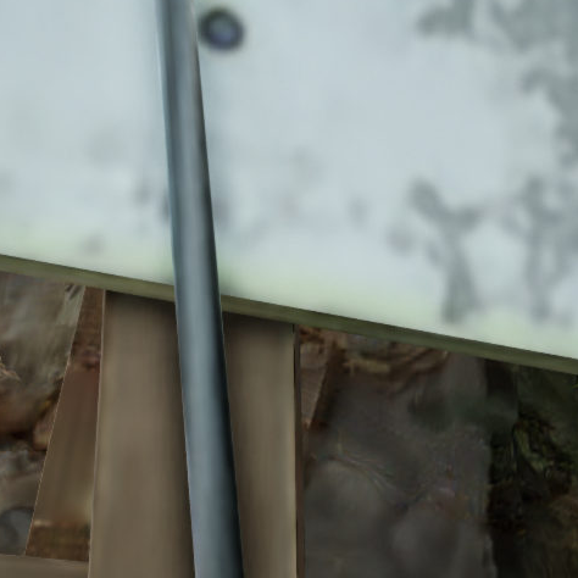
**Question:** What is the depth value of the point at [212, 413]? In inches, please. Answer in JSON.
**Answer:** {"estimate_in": 4.5}

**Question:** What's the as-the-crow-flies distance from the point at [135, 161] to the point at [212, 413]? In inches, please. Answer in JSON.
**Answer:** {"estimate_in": 1.8}

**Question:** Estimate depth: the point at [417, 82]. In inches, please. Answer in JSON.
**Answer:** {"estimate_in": 5.7}

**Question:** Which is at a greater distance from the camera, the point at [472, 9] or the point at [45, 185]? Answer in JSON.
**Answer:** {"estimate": "point at [472, 9]"}

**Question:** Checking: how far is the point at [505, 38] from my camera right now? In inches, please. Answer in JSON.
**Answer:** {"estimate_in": 6.0}

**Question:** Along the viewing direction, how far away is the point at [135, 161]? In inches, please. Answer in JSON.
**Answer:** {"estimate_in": 5.2}

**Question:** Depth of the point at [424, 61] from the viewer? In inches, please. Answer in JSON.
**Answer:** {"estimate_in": 5.8}

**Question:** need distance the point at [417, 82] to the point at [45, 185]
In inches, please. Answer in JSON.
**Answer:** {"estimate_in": 2.6}

